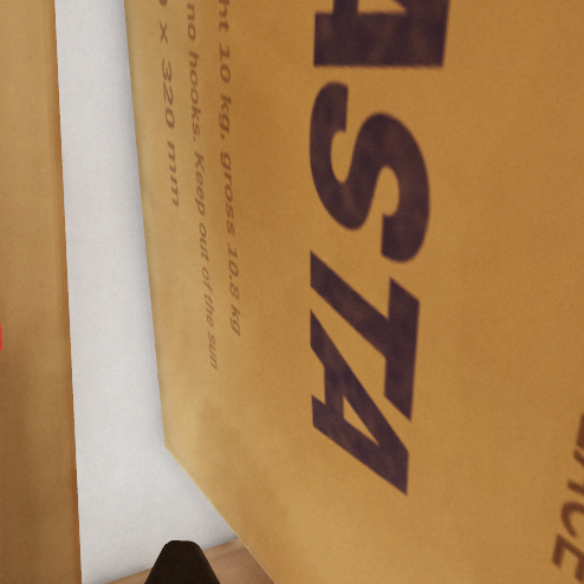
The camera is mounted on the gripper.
- Do I correct left or right to get aligned with the spot at (226, 497)?
- right
- Would a 9.7 cm advance of the TCP along its approach vector fall short of the spot at (226, 497)? True or false?
- true
